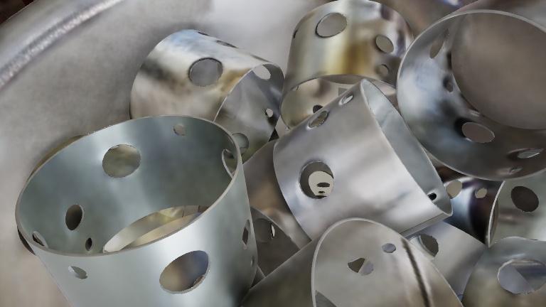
### Please tell me the depth of point (x=306, y=148) as seen from the camera. Give it in centimeters. A rough figure will do.
Roughly 24 cm.

### From this vantage point, how far off is the punched metal sleeve seen at (x=436, y=109) (centimeters)? A rough figure will do.
Around 28 cm.

### Depth of point (x=234, y=164) from the viewer (centimeters)? A rough figure will do.
It's roughly 33 cm from the lens.

